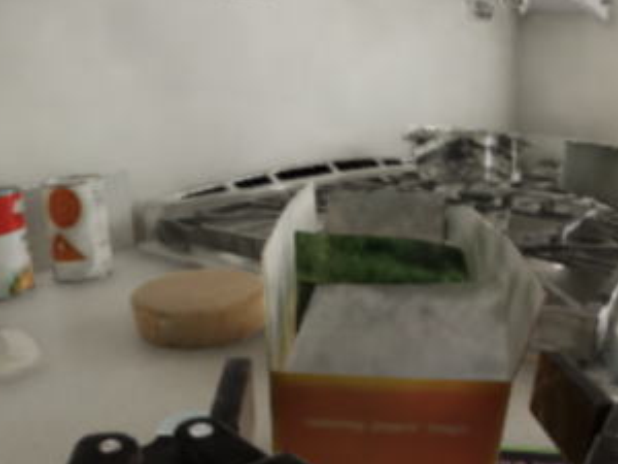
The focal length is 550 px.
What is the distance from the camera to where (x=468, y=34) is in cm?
142.6

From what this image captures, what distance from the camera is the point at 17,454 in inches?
10.28

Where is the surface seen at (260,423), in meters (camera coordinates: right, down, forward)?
(-0.028, 0.111, 0.301)

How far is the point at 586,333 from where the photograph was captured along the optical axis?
0.346 m

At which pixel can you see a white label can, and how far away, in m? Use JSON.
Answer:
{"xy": [71, 217], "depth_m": 0.549}

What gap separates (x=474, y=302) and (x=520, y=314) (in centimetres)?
1.6

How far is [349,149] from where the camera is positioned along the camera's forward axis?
3.575 ft

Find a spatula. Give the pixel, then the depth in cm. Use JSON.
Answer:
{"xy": [1, 345], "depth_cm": 38.8}

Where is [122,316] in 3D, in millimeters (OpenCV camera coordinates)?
(-168, 73, 468)

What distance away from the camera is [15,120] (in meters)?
0.589

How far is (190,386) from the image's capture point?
34.4 centimetres

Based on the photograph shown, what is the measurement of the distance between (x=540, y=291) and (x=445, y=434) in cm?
4.8

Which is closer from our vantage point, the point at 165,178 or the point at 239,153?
the point at 165,178

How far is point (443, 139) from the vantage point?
93.3 cm

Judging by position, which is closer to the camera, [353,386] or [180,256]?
[353,386]

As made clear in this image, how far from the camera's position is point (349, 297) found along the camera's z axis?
5.79 inches

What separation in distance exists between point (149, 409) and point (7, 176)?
1.387 ft

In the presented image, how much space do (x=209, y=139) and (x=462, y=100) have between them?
2.858 ft

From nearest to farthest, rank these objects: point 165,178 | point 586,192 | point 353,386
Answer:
point 353,386, point 165,178, point 586,192
